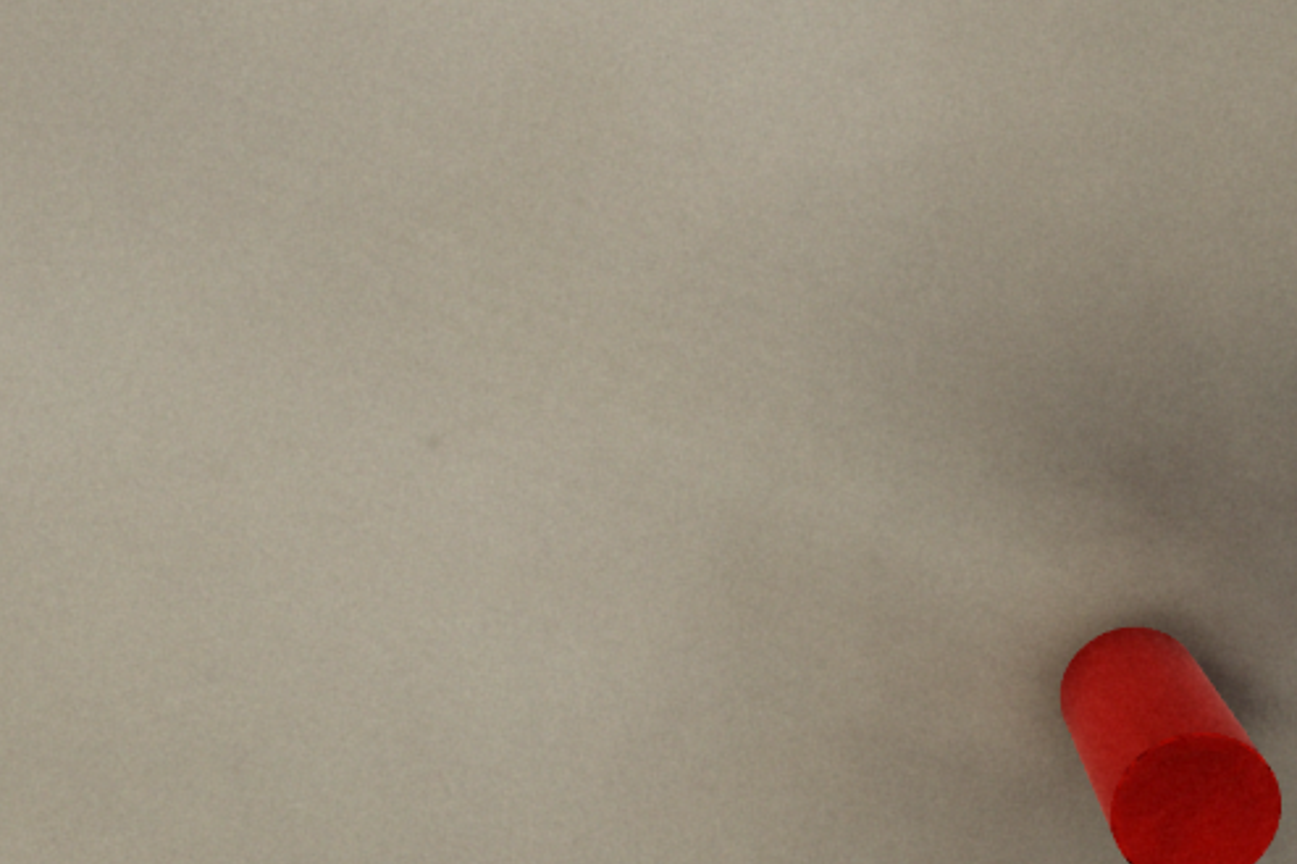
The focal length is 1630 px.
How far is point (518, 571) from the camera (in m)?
0.279
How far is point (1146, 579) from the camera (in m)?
0.278
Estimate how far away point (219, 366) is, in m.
0.269
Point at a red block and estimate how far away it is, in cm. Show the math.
Position in the image: (1167, 718)
Opposite edges: (1095, 792), (1236, 722)
Span in pixels = sqrt((1236 - 1095)^2 + (792 - 722)^2) = 157 px
True span: about 2.3 cm
Distance from the camera = focal length * true span / span in pixels = 1630 * 2.3 / 157 = 23.9 cm
